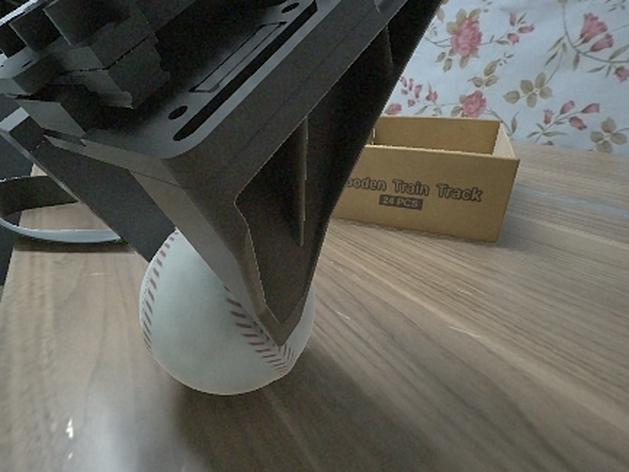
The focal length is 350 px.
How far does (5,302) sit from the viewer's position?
0.188 m

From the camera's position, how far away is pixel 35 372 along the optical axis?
144mm

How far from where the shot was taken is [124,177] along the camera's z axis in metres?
0.132

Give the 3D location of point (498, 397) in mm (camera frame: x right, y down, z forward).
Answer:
(72, 65, 154)

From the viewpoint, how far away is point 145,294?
115mm

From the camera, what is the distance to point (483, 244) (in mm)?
284

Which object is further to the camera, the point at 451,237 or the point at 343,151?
the point at 451,237

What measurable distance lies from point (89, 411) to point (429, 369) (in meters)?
0.145

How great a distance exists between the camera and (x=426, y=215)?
11.46 inches

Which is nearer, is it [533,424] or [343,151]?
[343,151]

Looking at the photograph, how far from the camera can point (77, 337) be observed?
166mm

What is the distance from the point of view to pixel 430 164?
0.276 metres

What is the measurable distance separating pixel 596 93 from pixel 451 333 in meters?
0.571

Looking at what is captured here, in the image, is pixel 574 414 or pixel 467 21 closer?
pixel 574 414

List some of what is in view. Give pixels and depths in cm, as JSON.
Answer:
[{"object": "black belt", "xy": [42, 195], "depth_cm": 33.1}]

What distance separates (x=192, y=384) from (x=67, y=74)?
0.334 feet

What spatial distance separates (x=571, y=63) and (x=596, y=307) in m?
0.526

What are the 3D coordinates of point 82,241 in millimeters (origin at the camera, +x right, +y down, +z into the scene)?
(-179, 4, 247)
